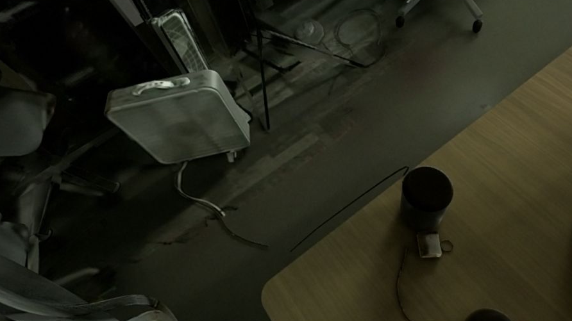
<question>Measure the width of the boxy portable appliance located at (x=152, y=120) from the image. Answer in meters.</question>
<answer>about 0.54 m</answer>
